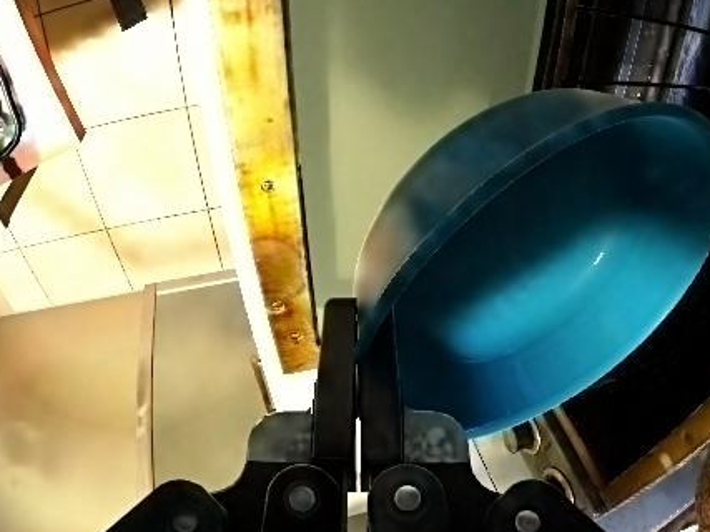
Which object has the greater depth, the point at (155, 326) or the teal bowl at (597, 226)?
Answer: The point at (155, 326) sits farther back.
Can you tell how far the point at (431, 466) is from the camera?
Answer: Estimated at 68 millimeters.
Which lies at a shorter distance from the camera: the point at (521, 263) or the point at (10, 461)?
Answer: The point at (521, 263), by the look of it.
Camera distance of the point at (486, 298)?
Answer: Looks like 143 millimeters.
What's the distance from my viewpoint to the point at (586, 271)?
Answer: It's about 144 millimeters away.
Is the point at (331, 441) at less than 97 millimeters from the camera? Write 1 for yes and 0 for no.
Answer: 1
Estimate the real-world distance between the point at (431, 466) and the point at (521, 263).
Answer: Somewhere around 87 millimeters.
